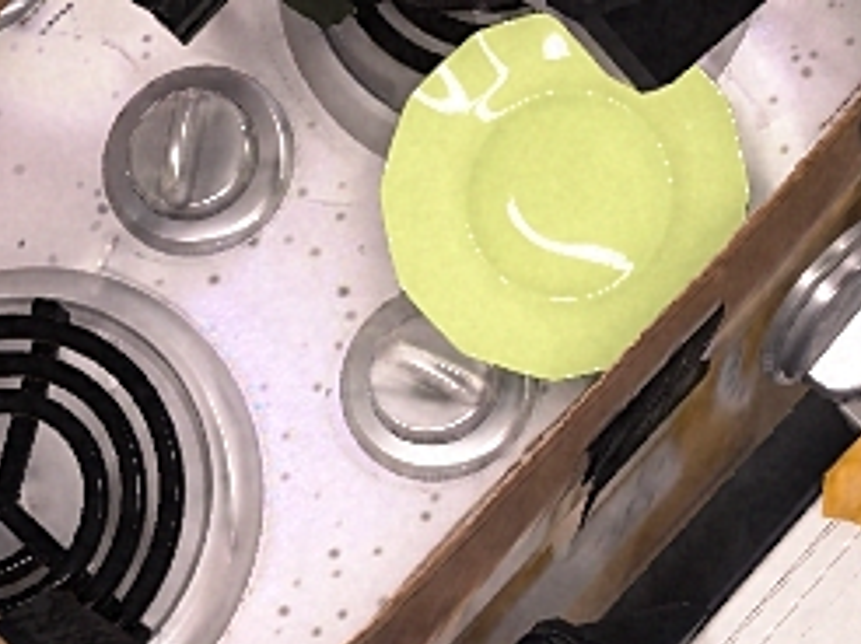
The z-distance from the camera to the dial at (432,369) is 47 in.
